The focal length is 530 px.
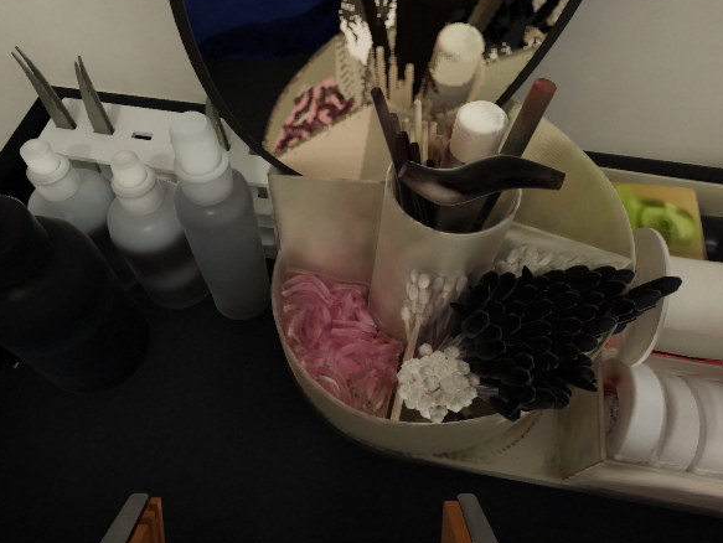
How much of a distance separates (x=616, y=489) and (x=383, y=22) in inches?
9.08

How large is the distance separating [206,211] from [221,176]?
0.062 ft

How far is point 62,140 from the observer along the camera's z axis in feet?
0.899

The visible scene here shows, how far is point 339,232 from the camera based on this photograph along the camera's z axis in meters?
0.243

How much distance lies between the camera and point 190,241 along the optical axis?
0.792ft

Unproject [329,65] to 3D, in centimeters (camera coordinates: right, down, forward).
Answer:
(-1.1, -6.8, 17.4)

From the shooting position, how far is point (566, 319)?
0.613 feet

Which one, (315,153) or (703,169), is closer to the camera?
(315,153)

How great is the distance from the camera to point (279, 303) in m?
0.270

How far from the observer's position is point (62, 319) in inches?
8.48

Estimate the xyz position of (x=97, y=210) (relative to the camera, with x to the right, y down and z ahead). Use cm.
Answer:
(-13.2, -3.1, 25.8)

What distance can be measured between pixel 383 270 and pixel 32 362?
167 millimetres

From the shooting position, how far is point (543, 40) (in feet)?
0.584

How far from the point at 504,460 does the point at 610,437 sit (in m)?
0.054

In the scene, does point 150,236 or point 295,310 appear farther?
point 295,310

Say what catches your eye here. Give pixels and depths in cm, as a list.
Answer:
- dark red cylinder (540, 98): 16.2 cm
- black squeeze bottle (70, 334): 22.5 cm
- translucent bottle (236, 280): 26.6 cm
- dark wavy strip (489, 172): 16.6 cm
- white cotton swabs (428, 372): 19.1 cm

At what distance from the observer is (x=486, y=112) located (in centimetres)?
18.1

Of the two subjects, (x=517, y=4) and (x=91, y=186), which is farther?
(x=91, y=186)
